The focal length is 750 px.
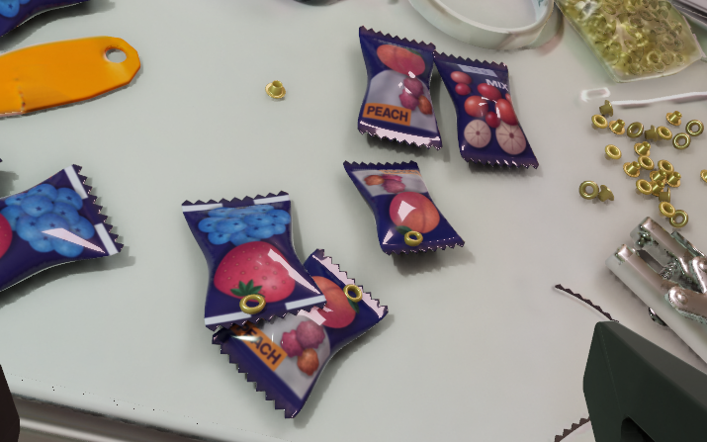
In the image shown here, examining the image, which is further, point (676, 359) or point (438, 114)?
point (438, 114)

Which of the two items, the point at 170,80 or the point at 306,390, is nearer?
the point at 306,390

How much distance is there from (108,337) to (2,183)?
0.069 metres

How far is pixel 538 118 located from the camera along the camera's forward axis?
364 mm

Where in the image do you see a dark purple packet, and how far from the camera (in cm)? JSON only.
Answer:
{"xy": [399, 92], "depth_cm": 32.4}

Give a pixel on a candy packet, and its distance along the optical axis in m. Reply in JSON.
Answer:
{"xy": [52, 211], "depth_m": 0.251}

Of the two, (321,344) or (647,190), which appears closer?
(321,344)

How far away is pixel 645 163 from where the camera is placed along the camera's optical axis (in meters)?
0.364

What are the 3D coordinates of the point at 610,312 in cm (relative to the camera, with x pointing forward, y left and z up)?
(31.0, -10.6, -3.8)

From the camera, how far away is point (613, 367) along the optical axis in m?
0.108

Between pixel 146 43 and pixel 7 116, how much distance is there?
0.067 meters

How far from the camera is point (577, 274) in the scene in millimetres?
316

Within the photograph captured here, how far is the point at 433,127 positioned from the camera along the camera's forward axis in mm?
325

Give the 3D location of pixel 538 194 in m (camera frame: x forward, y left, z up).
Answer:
(0.336, -0.082, 0.012)

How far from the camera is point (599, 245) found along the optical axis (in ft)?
1.079

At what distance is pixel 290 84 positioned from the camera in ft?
1.080

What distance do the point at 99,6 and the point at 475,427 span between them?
9.06 inches

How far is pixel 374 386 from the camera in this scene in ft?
0.859

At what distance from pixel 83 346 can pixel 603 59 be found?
29.4 cm

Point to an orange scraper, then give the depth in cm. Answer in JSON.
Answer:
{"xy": [77, 57], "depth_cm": 30.0}
